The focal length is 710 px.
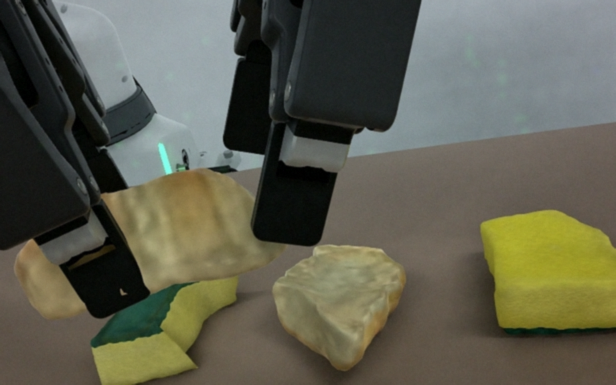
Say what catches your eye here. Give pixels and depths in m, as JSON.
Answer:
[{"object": "cream food chunk", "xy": [350, 280], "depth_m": 0.342}]

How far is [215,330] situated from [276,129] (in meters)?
0.198

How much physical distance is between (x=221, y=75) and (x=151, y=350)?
88.3 centimetres

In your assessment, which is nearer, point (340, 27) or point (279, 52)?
point (340, 27)

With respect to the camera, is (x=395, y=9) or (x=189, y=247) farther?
(x=189, y=247)

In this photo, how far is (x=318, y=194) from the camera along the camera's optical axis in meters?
0.211

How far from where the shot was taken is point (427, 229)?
415mm

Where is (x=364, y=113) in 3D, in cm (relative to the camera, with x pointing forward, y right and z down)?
(17.5, 1.4, -2.0)

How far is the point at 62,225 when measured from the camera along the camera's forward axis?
206 mm

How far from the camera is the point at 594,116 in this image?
1.064 m

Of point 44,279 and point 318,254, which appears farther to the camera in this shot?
point 318,254

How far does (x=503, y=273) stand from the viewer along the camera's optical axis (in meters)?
0.303

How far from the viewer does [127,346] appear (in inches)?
13.54

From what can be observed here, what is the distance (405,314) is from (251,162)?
0.918 metres

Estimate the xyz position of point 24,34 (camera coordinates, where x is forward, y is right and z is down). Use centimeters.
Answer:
(20.6, -8.3, -4.6)

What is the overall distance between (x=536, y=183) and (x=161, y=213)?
10.83 inches

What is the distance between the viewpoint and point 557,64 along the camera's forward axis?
104.2cm

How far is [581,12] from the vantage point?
1.001 m
